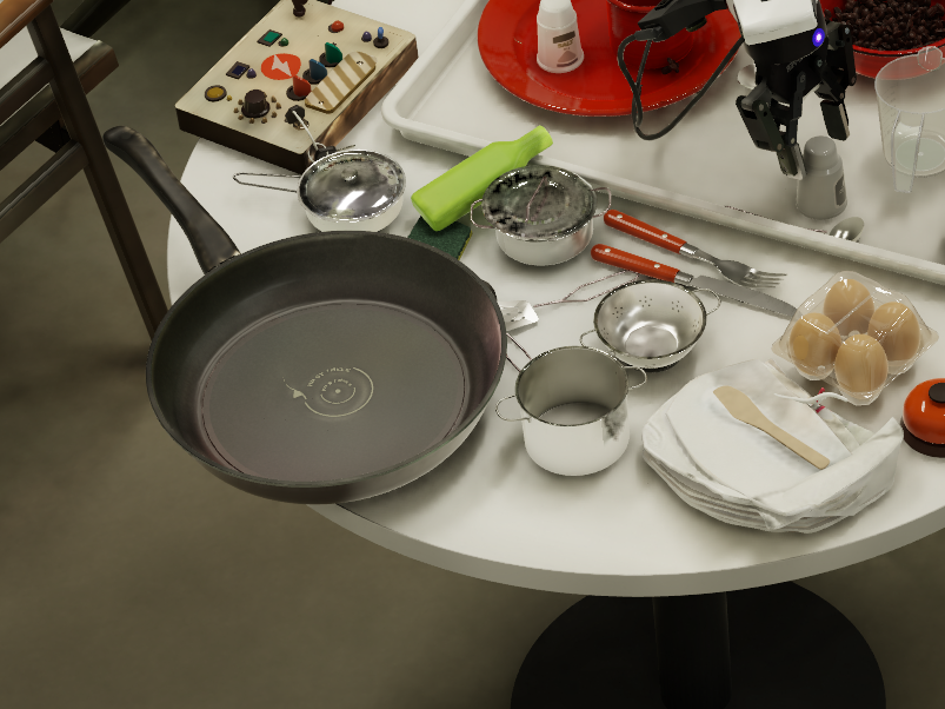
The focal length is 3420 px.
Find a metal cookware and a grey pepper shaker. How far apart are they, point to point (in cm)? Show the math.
Metal cookware: pixel (543, 207), depth ≈ 308.3 cm
Grey pepper shaker: pixel (818, 205), depth ≈ 308.4 cm
Gap across the image ≈ 24.8 cm
Depth gap = 308.4 - 308.3 = 0.1 cm
Total distance = √(gap across the image² + depth gap²) = √(24.8² + 0.1²) = 24.8 cm
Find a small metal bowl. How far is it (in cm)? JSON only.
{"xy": [646, 310], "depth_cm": 301.5}
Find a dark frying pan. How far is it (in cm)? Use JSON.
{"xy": [287, 397], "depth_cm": 298.6}
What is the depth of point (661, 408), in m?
2.921
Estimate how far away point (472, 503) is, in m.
2.887
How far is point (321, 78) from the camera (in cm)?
324.9
